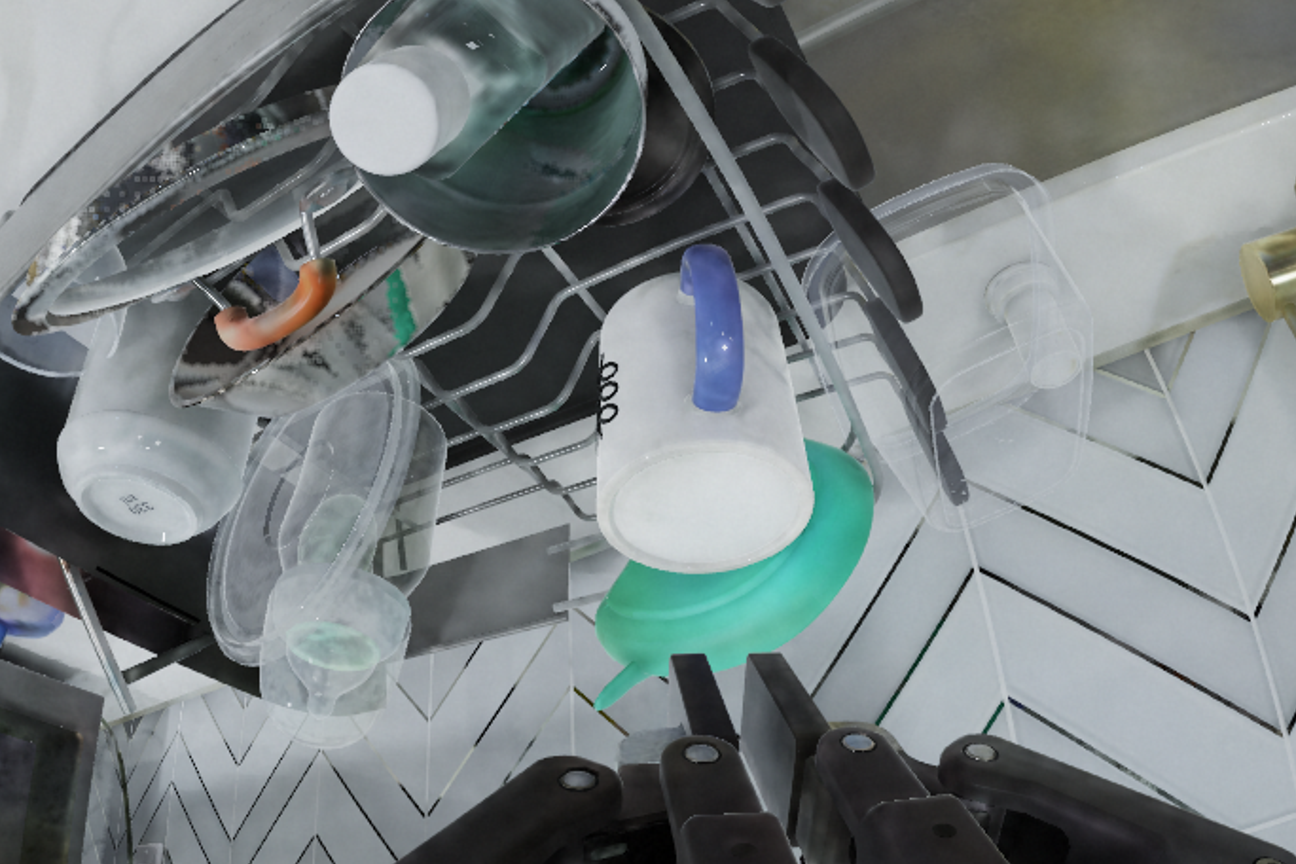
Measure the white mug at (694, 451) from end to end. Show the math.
Real size ≈ 12.2 cm
Edges: (659, 276), (718, 571)
Apparent size = √((718 - 659)² + (571 - 276)²) = 301 px
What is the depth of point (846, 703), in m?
0.492
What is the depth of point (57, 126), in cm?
31.0
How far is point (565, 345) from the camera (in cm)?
45.5
